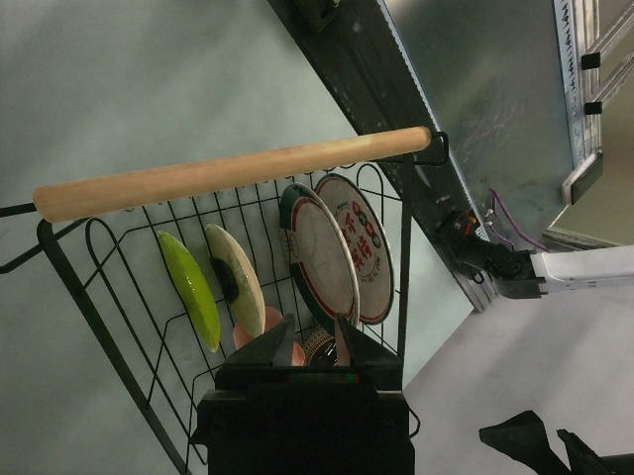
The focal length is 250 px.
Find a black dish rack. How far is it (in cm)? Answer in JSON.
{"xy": [182, 177], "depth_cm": 14.0}
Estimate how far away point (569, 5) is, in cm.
48.5
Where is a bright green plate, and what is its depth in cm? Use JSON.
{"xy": [186, 263], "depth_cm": 24.1}
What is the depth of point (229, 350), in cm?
43.5
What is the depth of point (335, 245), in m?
0.285
